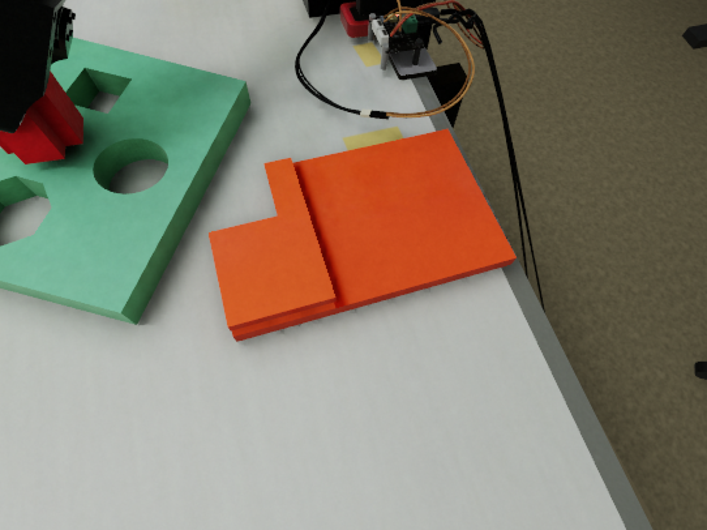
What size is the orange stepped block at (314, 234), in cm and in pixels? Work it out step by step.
Physical size ≈ 17.2 cm
Endpoints: (214, 263), (479, 188)
Size in the image = √((479 − 214)² + (263 − 188)²) = 275 px
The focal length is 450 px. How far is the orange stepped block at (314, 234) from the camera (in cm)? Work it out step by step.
Depth = focal length × physical size ÷ size in the image = 450 × 17.2 ÷ 275 = 28.1 cm
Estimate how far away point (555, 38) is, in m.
1.52
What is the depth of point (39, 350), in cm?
24.1
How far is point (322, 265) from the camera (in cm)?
25.7
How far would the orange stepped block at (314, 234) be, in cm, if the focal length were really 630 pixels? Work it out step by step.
Depth = focal length × physical size ÷ size in the image = 630 × 17.2 ÷ 275 = 39.4 cm
